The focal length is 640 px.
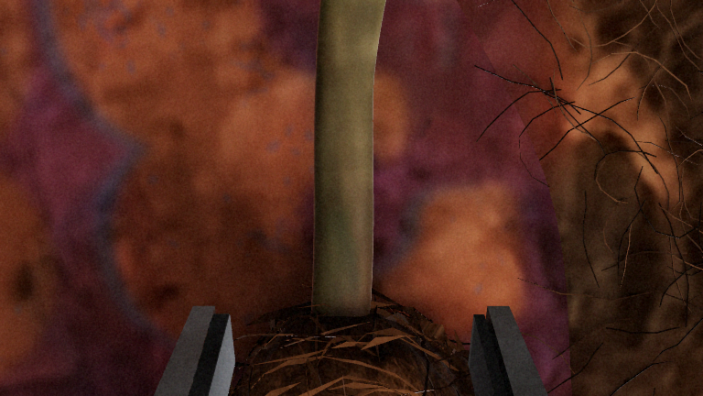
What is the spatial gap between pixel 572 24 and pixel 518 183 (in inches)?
2.13

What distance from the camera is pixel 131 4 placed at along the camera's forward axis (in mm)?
209

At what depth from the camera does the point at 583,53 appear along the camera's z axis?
20.9 cm

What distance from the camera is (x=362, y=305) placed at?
0.581 ft

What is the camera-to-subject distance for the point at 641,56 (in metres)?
0.209

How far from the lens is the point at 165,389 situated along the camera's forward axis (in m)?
0.102

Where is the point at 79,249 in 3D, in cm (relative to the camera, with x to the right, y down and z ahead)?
(-9.4, 1.8, 22.2)

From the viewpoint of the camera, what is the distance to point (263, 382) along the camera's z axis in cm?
16.8

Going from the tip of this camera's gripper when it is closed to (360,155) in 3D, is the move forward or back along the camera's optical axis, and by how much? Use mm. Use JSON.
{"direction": "forward", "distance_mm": 46}

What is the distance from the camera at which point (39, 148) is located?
0.216 metres

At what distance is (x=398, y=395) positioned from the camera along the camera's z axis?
0.162 meters

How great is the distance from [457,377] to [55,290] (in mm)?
140

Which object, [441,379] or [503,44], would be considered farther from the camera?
[503,44]

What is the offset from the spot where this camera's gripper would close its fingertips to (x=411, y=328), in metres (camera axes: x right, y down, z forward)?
(0.017, 0.010, 0.058)

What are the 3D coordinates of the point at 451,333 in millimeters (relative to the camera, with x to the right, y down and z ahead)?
(35, 47, 226)

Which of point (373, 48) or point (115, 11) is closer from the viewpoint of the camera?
point (373, 48)

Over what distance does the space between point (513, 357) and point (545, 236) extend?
0.393ft

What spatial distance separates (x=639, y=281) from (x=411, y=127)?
0.092 meters

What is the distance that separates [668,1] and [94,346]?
0.224 metres

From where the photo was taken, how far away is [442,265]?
222 mm

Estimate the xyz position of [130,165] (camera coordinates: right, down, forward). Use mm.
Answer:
(-75, -11, 217)

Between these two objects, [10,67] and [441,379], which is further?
[10,67]

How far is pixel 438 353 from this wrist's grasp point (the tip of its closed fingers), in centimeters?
7.4

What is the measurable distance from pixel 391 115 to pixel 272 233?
0.186ft

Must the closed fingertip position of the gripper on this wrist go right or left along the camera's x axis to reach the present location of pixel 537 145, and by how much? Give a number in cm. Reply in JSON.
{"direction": "right", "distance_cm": 6.2}
